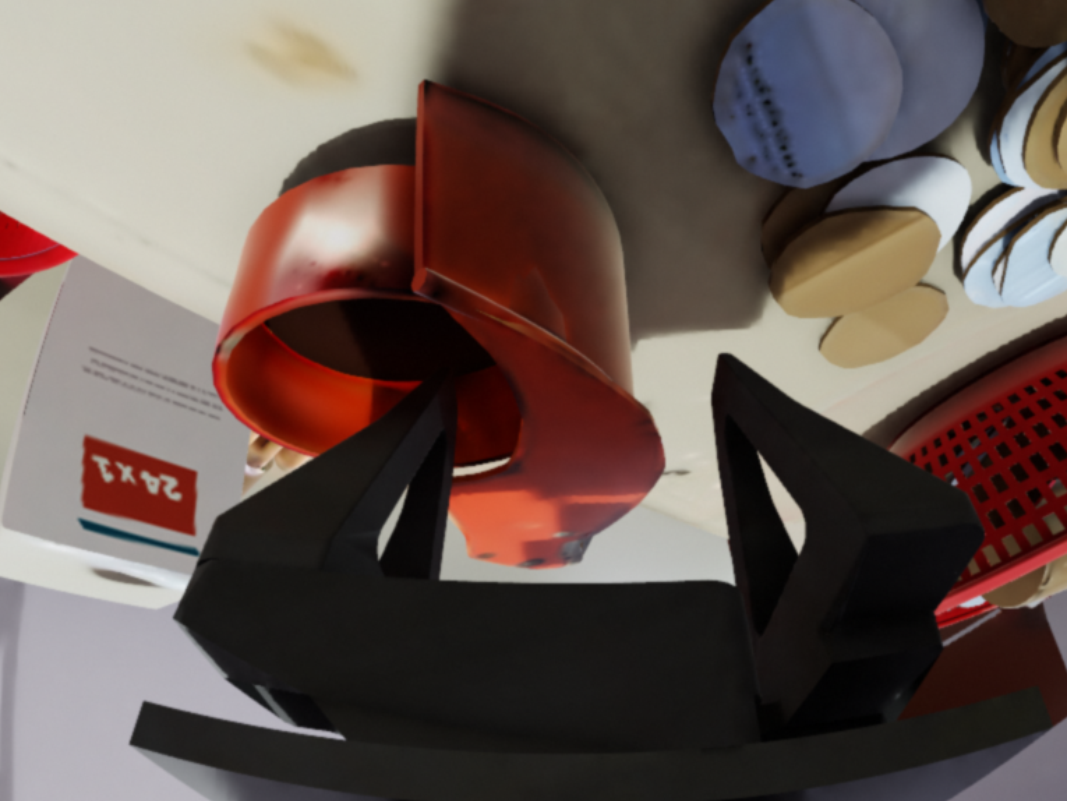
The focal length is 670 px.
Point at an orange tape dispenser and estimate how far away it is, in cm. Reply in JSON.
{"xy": [346, 265], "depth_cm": 10.1}
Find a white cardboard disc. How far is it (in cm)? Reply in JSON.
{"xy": [815, 127], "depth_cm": 13.8}
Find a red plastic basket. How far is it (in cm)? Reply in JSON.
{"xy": [937, 422], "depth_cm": 27.9}
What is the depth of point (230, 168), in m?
0.134
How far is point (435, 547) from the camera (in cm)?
13.2
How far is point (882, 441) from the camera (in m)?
0.330
